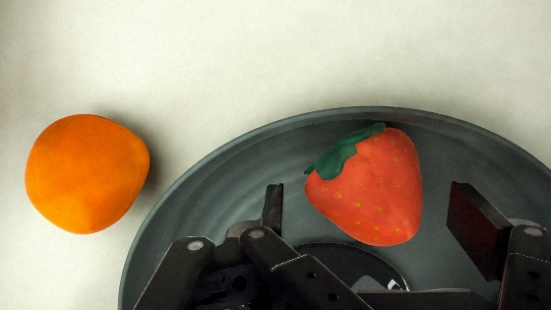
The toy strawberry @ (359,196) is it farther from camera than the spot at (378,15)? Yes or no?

no

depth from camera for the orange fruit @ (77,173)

~168 mm

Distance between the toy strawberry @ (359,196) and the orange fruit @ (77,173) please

~121 mm

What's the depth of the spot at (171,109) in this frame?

~202 mm

